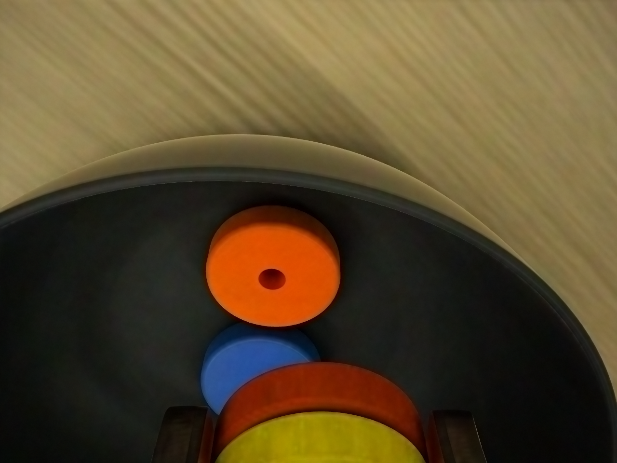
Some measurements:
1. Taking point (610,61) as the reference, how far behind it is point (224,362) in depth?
0.030 m
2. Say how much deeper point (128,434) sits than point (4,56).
0.055 m
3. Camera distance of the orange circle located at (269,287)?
0.180 m
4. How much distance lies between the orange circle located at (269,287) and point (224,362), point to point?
0.031 m
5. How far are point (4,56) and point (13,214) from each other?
0.072 m
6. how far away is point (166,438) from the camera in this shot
0.102 m
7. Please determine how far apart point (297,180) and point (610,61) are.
0.103 m
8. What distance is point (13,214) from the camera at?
0.109 m
